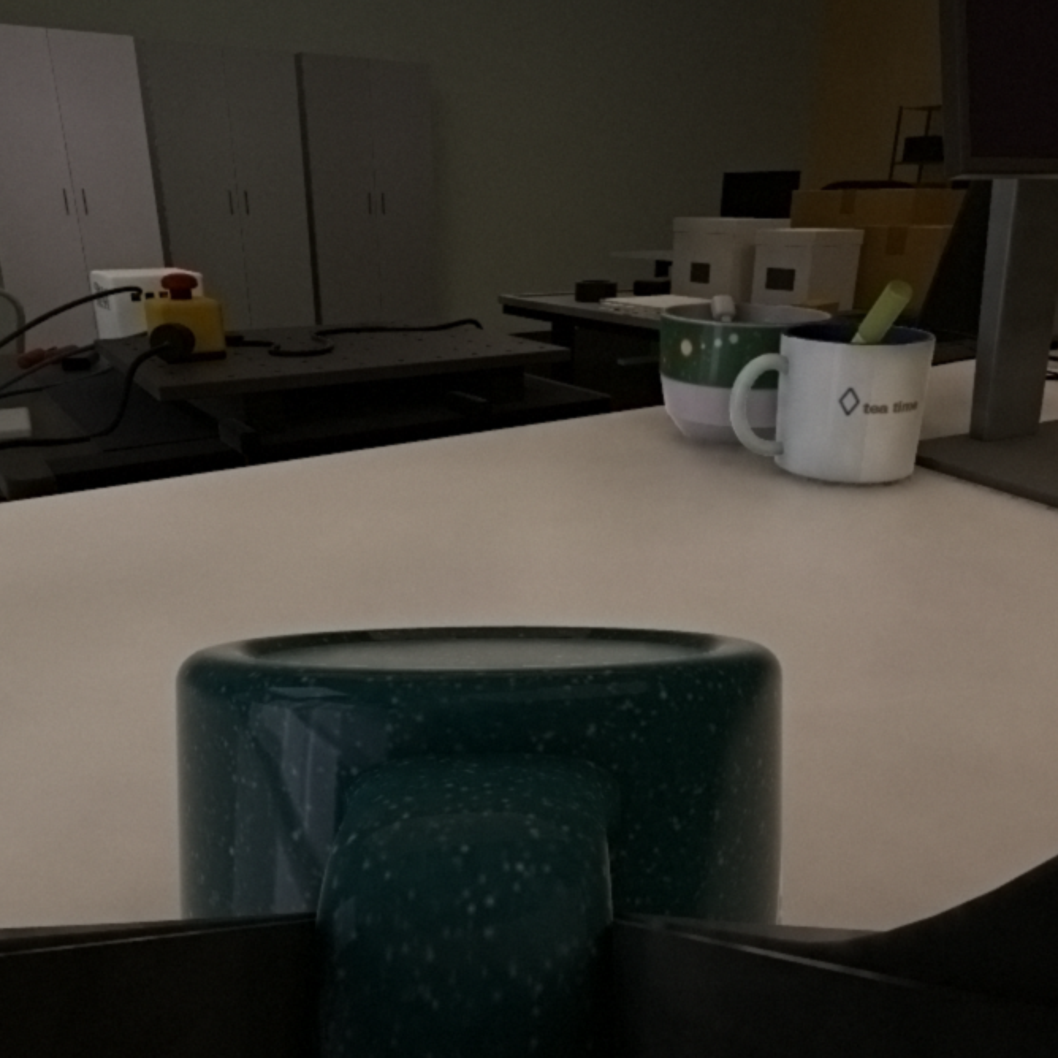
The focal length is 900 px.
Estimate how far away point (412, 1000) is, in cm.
7.1
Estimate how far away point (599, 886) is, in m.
0.079
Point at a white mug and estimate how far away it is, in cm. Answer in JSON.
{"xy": [873, 418], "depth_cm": 58.6}
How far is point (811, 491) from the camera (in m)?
0.598
